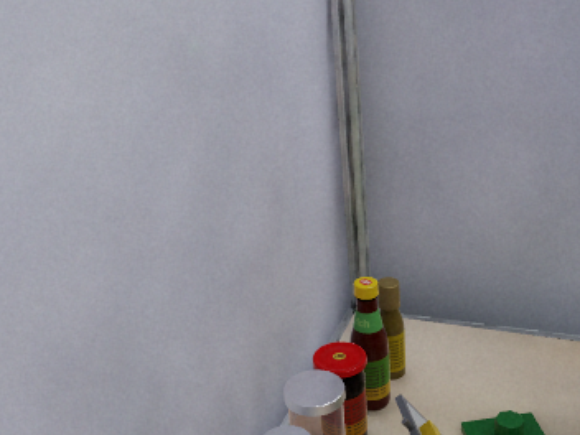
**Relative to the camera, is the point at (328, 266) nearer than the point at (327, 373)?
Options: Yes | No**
No

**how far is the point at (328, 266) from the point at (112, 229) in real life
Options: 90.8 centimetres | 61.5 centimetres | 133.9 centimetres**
61.5 centimetres

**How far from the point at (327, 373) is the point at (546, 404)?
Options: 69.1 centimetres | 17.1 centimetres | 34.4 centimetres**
34.4 centimetres

